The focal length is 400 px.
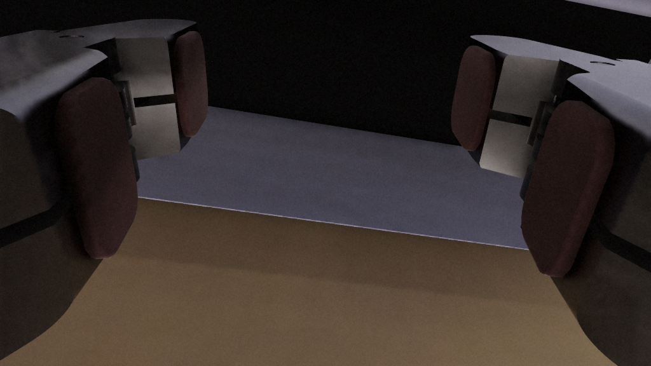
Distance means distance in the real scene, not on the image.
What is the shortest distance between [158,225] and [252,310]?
111 mm

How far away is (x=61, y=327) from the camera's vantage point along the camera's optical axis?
24.3 cm

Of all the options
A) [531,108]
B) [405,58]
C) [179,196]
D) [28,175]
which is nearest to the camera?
[28,175]

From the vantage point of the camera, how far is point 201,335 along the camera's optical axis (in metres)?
0.26

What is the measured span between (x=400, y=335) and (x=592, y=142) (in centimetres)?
24.9

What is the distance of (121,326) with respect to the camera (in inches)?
9.86

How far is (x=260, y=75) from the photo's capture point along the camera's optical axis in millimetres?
297

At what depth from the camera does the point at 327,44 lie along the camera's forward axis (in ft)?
0.94

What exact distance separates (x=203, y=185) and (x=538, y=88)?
18.5 centimetres

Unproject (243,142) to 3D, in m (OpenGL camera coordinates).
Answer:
(-0.056, 0.028, -0.279)

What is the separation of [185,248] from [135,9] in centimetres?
17.2

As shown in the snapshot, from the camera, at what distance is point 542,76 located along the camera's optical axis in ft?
0.34

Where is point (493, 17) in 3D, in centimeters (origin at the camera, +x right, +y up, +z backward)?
(11.5, 11.4, -27.7)

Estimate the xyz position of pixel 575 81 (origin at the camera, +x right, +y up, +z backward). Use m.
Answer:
(0.047, 0.019, -0.075)

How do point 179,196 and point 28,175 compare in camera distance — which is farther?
point 179,196

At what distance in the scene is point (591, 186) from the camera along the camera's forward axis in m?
0.06

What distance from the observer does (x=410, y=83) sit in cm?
30.3

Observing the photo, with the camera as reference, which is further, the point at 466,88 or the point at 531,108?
the point at 466,88

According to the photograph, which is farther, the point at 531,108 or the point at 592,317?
the point at 531,108

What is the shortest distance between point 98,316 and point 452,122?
9.47 inches

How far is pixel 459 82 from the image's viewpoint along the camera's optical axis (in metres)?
0.14

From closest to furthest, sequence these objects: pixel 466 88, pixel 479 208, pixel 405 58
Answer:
pixel 466 88 < pixel 479 208 < pixel 405 58

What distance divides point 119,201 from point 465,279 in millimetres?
318
